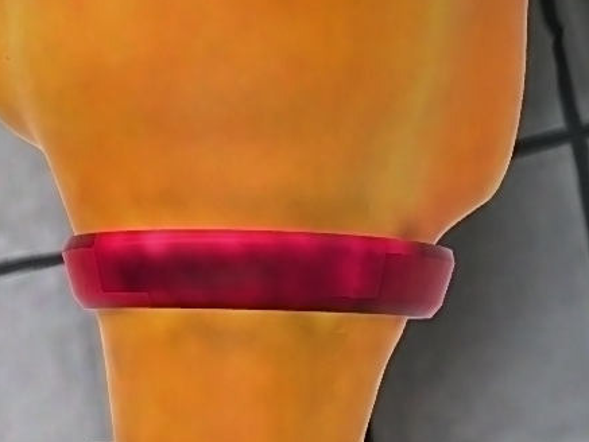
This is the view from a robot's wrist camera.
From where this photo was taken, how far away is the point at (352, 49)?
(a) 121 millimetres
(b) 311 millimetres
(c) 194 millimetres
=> a
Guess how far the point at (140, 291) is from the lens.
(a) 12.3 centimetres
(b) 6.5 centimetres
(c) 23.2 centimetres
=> a
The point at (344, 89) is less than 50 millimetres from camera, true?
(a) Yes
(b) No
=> b
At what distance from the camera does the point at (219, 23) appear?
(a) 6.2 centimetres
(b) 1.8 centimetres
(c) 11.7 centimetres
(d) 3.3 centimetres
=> c
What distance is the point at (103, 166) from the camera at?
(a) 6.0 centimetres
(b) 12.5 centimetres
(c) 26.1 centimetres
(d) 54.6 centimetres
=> b
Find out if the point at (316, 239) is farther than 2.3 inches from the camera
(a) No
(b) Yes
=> b
